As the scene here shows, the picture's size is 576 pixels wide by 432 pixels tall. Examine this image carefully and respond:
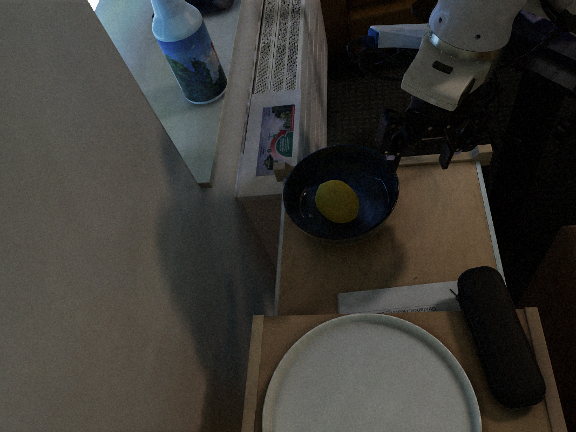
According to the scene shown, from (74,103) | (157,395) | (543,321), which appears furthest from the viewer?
(543,321)

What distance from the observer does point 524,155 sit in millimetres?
1110

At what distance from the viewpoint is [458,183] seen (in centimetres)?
79.9

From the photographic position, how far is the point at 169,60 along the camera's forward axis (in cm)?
83.0

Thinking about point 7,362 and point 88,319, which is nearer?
point 7,362

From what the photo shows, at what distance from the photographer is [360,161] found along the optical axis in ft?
2.678

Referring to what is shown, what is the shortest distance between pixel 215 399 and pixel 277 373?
0.241 m

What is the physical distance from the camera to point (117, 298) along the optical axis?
0.548 meters

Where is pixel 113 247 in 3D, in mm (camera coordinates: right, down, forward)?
(-197, 35, 545)

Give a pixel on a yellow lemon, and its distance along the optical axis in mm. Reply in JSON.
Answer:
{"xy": [341, 205], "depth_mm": 742}

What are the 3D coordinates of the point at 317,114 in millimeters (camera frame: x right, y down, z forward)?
(87, -301, 1404)

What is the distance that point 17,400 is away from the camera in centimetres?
39.6

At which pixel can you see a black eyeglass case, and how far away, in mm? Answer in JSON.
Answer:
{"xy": [476, 294], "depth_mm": 617}

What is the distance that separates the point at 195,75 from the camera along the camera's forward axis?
0.847m

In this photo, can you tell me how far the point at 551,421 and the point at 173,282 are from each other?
1.695 ft

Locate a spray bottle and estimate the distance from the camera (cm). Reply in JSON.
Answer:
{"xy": [171, 31], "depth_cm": 77.8}

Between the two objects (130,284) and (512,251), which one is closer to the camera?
(130,284)

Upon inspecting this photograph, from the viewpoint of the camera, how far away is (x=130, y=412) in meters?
0.559

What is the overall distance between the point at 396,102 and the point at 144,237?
4.878ft

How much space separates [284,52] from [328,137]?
2.180 feet
